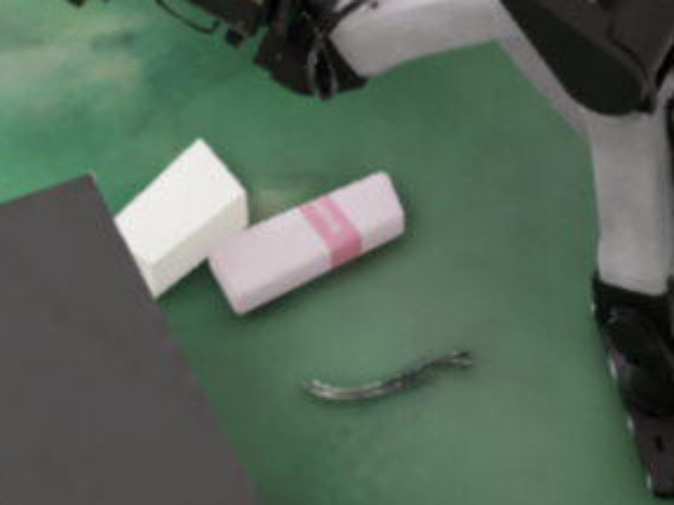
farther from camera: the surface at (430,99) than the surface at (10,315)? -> Yes
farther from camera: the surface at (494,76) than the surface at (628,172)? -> Yes
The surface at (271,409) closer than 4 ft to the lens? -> No
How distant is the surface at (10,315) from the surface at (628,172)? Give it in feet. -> Approximately 1.6 ft
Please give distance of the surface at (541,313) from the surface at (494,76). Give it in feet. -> Approximately 0.8 ft
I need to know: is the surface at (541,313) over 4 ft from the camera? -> Yes
